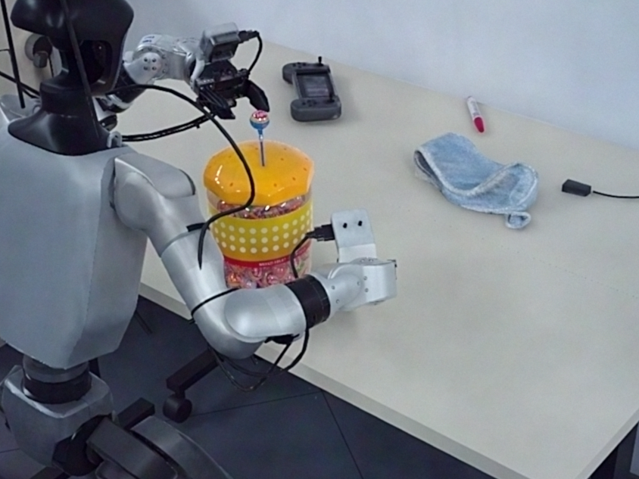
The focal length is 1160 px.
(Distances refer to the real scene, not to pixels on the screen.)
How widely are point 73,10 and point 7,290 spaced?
38.1 cm

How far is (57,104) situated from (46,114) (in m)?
0.025

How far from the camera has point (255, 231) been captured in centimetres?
155.0

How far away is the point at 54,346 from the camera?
4.695 feet

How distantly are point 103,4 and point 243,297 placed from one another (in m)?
0.378

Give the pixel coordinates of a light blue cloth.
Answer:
(462, 175)

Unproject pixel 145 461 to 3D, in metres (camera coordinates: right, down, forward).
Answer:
(-0.229, 0.293, 1.522)

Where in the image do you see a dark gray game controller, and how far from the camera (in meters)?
(310,90), 2.198 meters

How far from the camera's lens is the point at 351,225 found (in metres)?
1.492

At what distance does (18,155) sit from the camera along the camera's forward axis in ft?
4.579

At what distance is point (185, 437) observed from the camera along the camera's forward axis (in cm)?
156.7

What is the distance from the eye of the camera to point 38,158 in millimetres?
1376

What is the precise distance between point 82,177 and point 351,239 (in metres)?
0.354

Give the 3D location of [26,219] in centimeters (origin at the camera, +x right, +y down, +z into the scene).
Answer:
(-35.8, -2.4, 140.2)

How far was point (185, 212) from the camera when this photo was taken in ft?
4.347

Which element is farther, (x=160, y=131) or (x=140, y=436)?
(x=160, y=131)

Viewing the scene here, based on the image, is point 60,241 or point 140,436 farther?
point 140,436

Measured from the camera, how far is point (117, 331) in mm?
1486

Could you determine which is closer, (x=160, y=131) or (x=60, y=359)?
(x=60, y=359)
